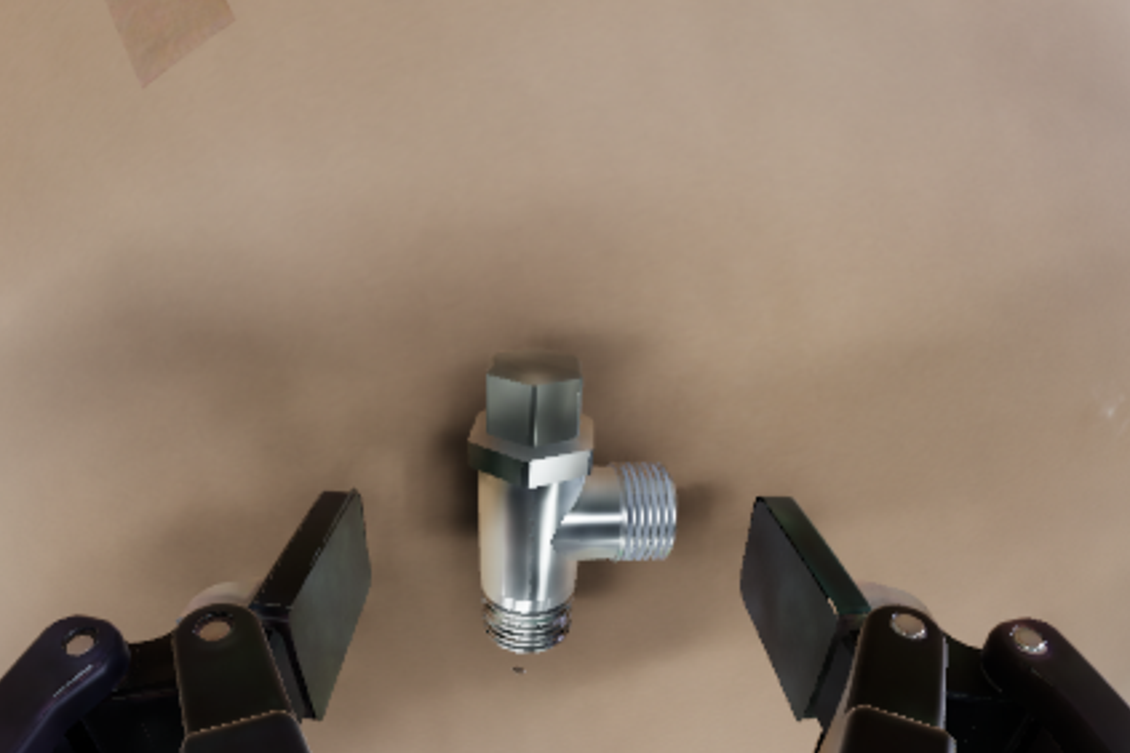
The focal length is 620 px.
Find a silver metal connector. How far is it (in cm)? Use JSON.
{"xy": [524, 607], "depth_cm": 11.5}
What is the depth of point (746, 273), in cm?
10.9
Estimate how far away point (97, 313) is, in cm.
10.9
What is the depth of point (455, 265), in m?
0.108
